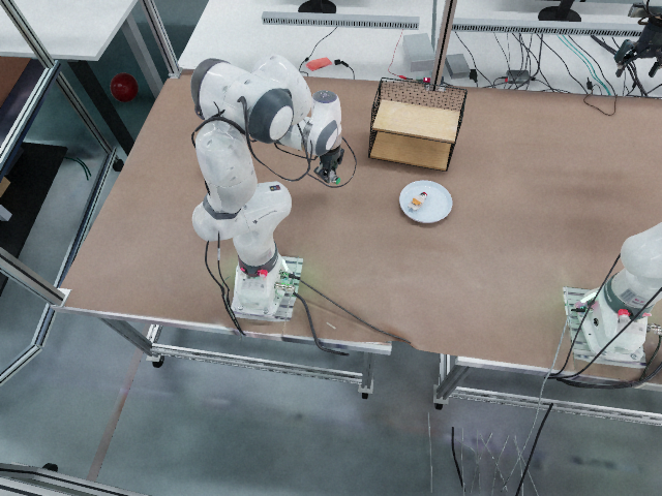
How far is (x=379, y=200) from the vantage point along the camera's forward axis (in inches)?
60.90

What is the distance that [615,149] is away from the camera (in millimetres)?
1629

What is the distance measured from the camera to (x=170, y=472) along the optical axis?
178.5 cm

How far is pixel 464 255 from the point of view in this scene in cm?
141.5

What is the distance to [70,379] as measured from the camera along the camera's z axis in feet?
6.580

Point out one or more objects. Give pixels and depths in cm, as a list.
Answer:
- light blue plate [435, 200]: 153.0 cm
- wooden wire shelf [421, 147]: 164.6 cm

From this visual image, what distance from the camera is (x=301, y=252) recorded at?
144.7 cm

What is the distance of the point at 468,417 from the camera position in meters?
1.849

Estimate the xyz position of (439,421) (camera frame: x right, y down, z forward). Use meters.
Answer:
(0.469, 0.751, 1.848)

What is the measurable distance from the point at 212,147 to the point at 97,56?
1759mm

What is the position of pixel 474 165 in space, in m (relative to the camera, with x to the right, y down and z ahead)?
(0.543, -0.312, 1.614)

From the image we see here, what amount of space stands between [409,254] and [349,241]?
8.17 inches

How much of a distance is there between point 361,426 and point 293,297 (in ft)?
2.703

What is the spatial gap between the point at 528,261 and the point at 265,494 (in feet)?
4.472

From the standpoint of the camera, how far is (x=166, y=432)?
73.55 inches

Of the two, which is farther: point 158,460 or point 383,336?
point 158,460

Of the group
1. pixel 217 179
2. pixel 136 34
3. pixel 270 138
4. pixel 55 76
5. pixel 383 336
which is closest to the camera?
pixel 270 138

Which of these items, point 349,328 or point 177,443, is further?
point 177,443
